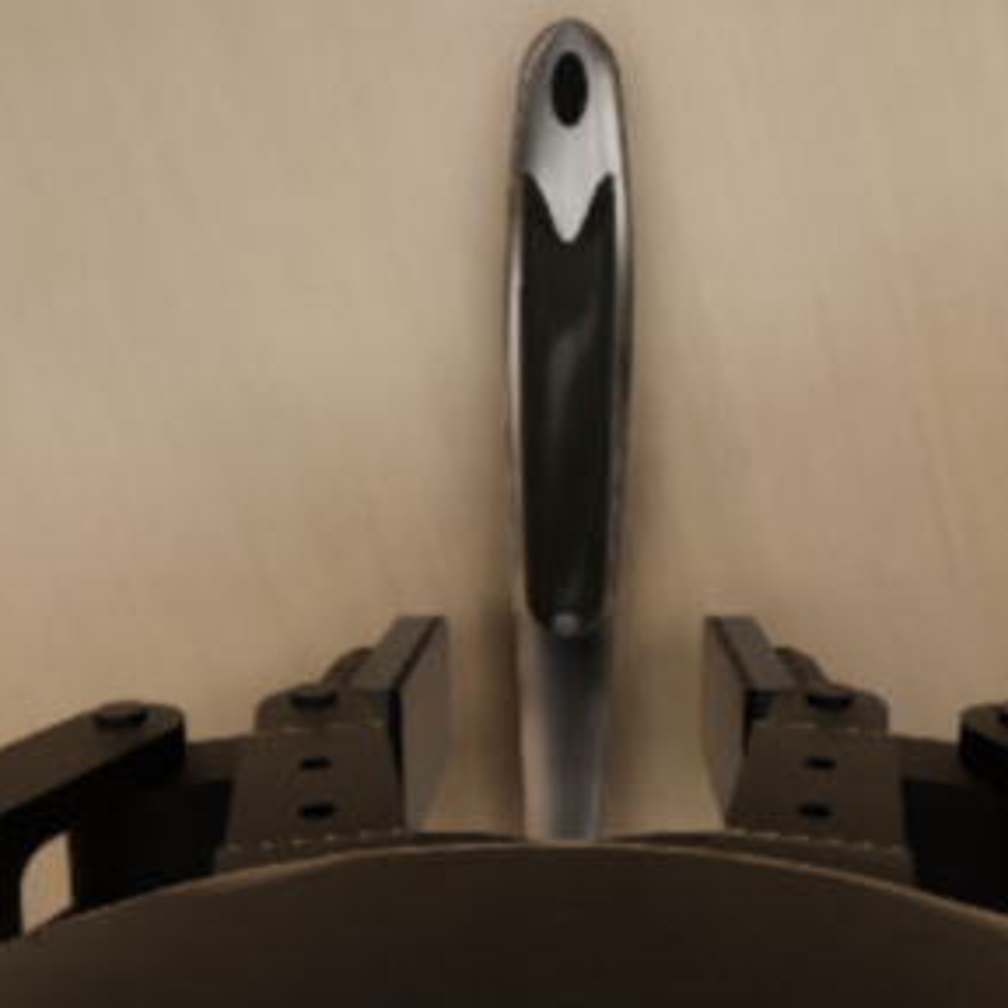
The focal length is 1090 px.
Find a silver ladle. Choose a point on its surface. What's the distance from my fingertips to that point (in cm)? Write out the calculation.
Where the fingertips would meet: at (575, 694), depth ≈ 15.6 cm
Silver ladle: at (565, 428), depth ≈ 16.3 cm
Ahead = object depth - fingertip depth = 16.3 - 15.6 = 0.7 cm
Right of the fingertips ≈ -0.2 cm
Down from the fingertips ≈ -3.8 cm
Total distance = √(ahead² + right² + down²) = √(0.7² + (-0.2)² + (-3.8)²) = 3.9 cm
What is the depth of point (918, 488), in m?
0.182
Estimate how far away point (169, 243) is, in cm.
17.8
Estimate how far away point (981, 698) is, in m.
0.187
